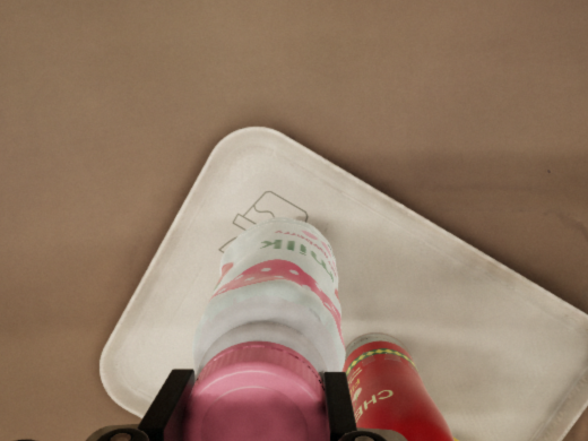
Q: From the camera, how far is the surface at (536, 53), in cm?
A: 34.0 centimeters from the camera.
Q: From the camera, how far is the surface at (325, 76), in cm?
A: 34.4 centimeters from the camera.
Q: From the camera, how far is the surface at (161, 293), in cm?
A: 36.0 centimeters from the camera.
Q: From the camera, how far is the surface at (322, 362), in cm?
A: 16.1 centimeters from the camera.
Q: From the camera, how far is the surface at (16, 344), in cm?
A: 37.2 centimeters from the camera.
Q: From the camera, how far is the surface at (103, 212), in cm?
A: 35.8 centimeters from the camera.
